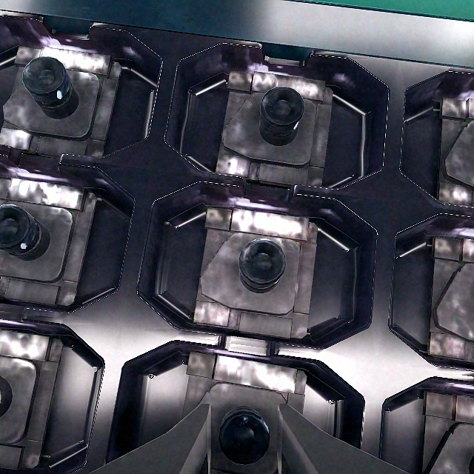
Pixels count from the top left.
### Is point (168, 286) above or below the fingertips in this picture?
Above.

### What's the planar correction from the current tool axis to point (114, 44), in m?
Left by 0.048 m, up by 0.109 m.

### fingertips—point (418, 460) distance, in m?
0.064 m.

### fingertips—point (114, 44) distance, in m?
0.141 m.

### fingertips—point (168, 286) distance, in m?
0.056 m.

